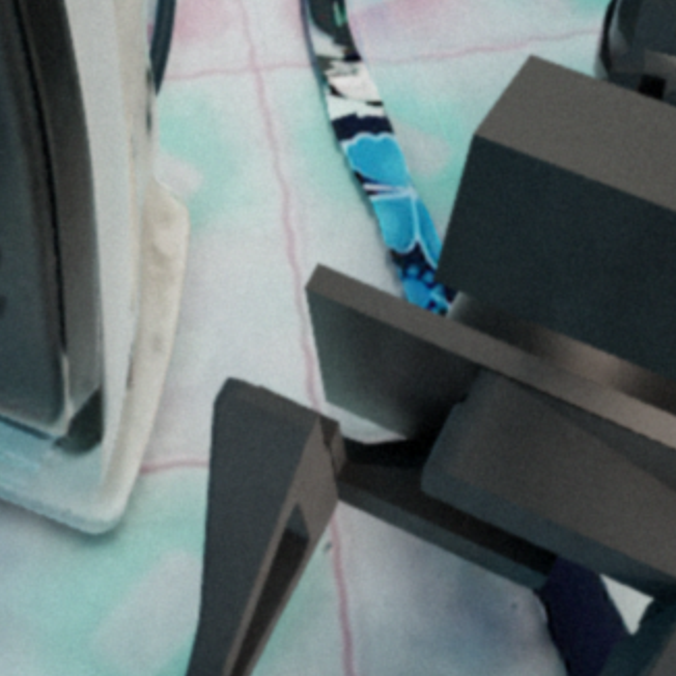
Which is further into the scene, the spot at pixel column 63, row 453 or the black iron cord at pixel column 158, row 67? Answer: The black iron cord at pixel column 158, row 67
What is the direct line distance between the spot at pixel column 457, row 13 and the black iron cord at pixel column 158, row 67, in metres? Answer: 0.114 m
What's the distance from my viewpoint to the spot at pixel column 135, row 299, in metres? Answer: 0.295 m
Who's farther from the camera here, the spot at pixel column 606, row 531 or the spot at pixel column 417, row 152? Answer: The spot at pixel column 417, row 152
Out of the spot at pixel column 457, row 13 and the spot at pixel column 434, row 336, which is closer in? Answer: The spot at pixel column 434, row 336
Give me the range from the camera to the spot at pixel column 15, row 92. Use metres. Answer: 0.178 m
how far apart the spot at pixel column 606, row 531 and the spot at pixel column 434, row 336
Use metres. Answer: 0.048 m
